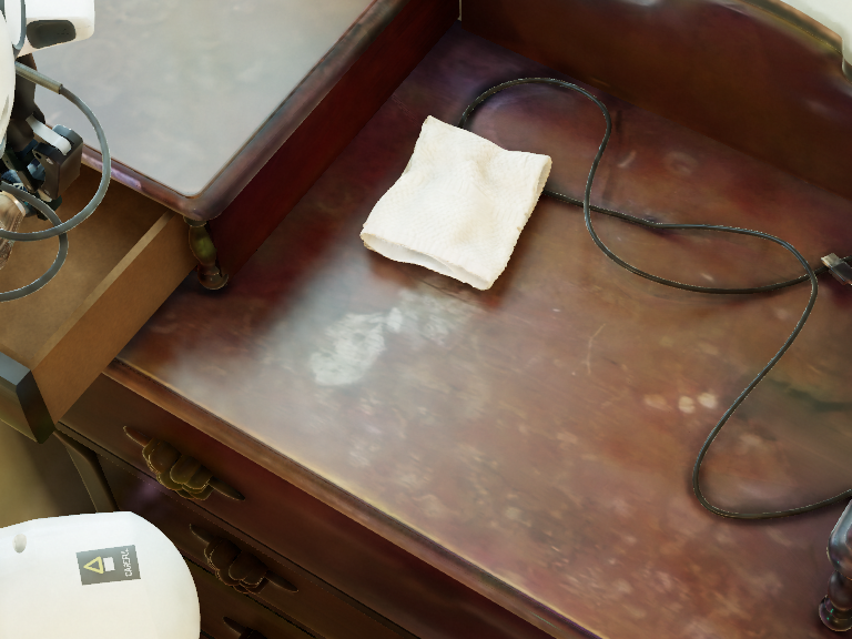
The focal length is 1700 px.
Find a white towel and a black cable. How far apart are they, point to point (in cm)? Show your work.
White towel: pixel (455, 194), depth ≈ 138.8 cm
Black cable: pixel (830, 263), depth ≈ 135.8 cm
Offset across the image ≈ 30.5 cm
Depth offset = 138.8 - 135.8 = 3.0 cm
Total distance = √(offset across the image² + depth offset²) = √(30.5² + 3.0²) = 30.6 cm
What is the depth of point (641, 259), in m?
1.39
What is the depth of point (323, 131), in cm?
142.1
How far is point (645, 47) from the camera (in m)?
1.43
